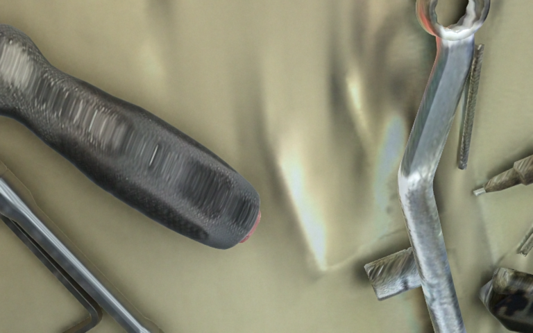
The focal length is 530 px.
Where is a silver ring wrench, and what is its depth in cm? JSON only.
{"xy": [449, 62], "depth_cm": 17.7}
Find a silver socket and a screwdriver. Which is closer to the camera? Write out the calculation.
Silver socket: at (404, 270), depth ≈ 21.0 cm
Screwdriver: at (98, 118), depth ≈ 16.6 cm
Compare the depths: 16.6 < 21.0
Closer: screwdriver
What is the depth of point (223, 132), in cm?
19.6
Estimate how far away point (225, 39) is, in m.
0.182
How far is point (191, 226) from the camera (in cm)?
17.8
